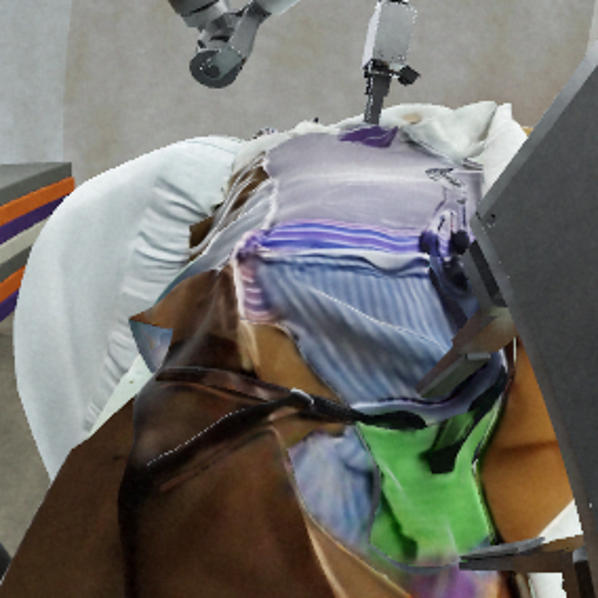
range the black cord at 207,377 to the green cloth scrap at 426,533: 123 millimeters
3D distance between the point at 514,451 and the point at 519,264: 142 millimeters
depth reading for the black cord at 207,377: 189 millimeters
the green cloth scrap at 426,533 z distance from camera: 164 millimeters
